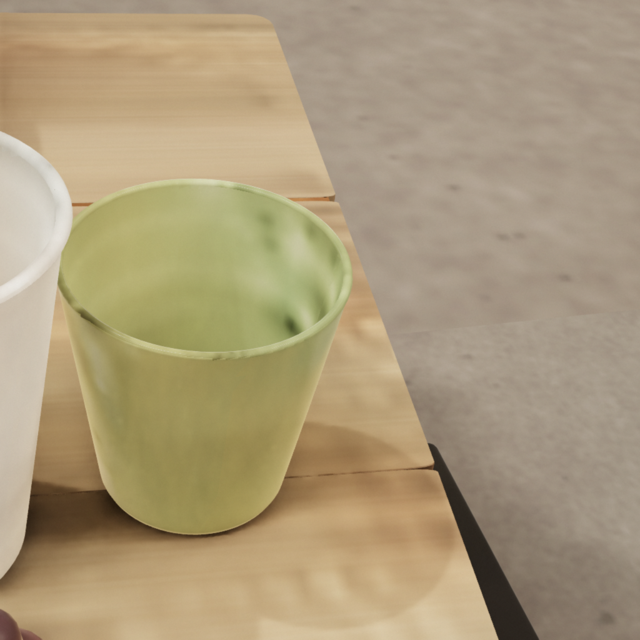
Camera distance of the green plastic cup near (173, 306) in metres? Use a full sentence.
From the lens, the green plastic cup near (173, 306) is about 0.397 m away.

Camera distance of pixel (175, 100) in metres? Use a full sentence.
From the lens, pixel (175, 100) is about 0.567 m away.

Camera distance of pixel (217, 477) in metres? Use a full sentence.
From the lens, pixel (217, 477) is about 0.357 m away.

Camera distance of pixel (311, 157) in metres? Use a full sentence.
From the lens, pixel (311, 157) is about 0.543 m away.

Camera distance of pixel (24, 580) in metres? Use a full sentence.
From the lens, pixel (24, 580) is about 0.361 m away.

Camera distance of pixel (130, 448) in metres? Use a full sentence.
From the lens, pixel (130, 448) is about 0.353 m away.

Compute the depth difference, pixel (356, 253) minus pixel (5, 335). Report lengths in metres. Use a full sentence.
Taking pixel (5, 335) as the reference, pixel (356, 253) is farther away by 0.203 m.

